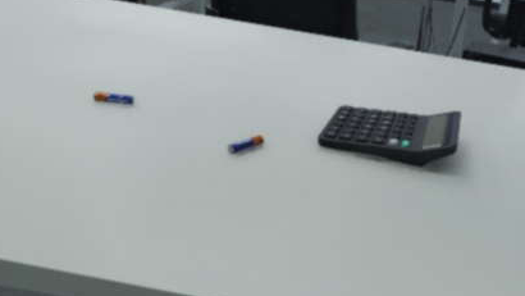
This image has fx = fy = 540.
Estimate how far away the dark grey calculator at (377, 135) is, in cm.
60.3
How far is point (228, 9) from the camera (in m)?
1.507
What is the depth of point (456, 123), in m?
0.624
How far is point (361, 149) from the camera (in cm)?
59.1
